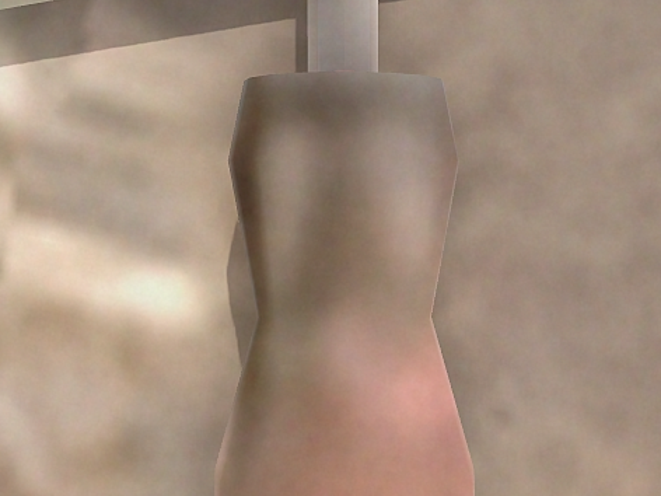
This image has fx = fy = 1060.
**Question:** Is the point at (369,355) less than 4 centimetres out from the lens? Return a boolean.
**Answer:** False

**Question:** If I drew a straight line from the point at (422,308) to the point at (216,492), how long would it be? Answer in centimeters. Digits only.
**Answer:** 2.6

**Question:** If you stretched a string from the point at (346,415) straight to the brown handled screwdriver seen at (300,474), how long would it be? Answer in centimeters. Digits only.
**Answer:** 0.6

**Question:** Does the brown handled screwdriver seen at (300,474) fall at a range of less than 5 centimetres from the camera? Return a boolean.
**Answer:** False

